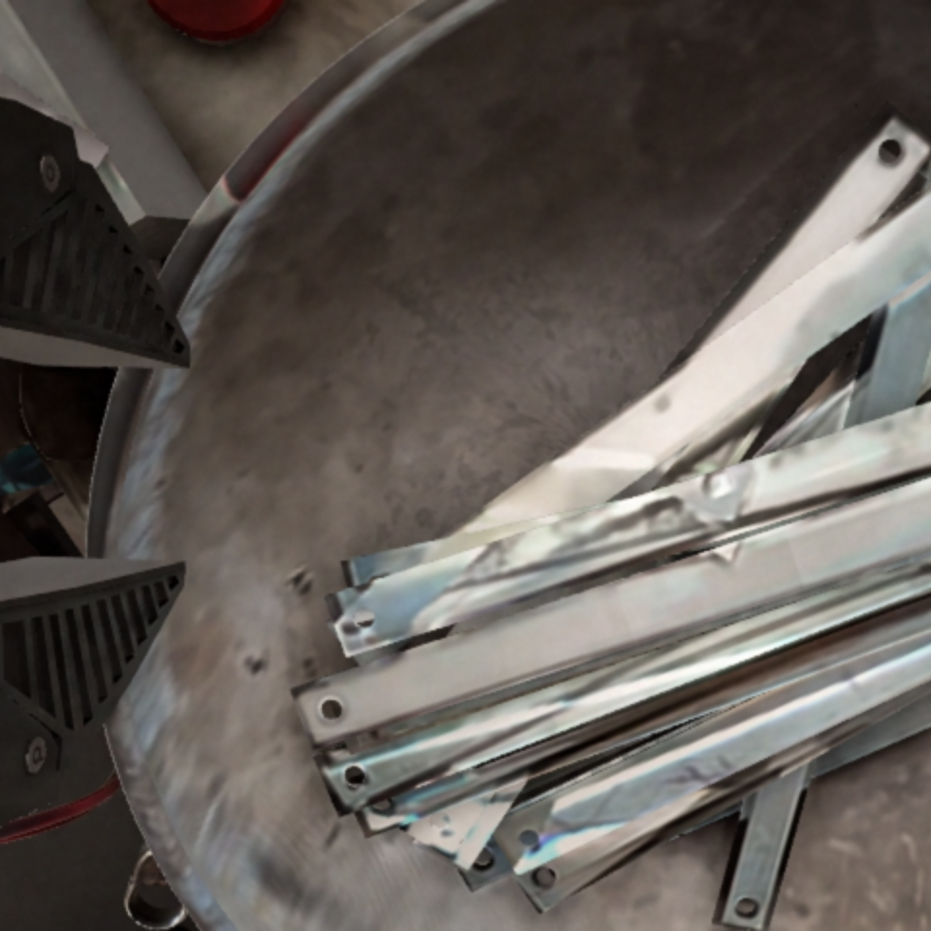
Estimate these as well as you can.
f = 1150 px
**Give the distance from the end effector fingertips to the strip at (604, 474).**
5.7 in

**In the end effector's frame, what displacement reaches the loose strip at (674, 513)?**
4.0 in right, 0.5 in down and 4.6 in forward

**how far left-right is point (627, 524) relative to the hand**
3.5 in right

